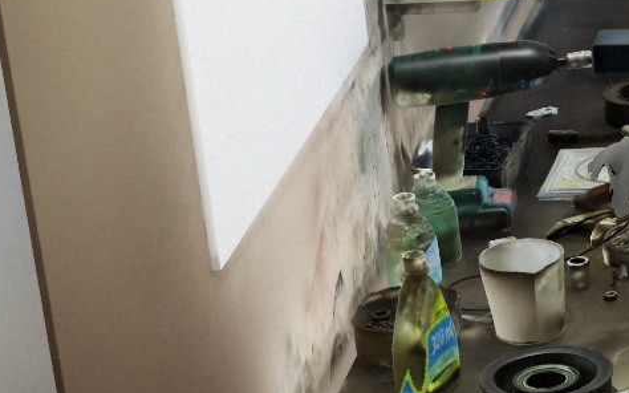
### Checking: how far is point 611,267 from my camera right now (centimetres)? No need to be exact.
361

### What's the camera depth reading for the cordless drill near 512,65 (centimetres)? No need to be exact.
368

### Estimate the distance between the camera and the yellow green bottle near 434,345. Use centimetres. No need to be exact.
333

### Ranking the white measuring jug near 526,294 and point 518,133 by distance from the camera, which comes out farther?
point 518,133

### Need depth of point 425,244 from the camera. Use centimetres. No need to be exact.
360

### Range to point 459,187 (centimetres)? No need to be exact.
375

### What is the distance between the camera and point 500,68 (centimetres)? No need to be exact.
368

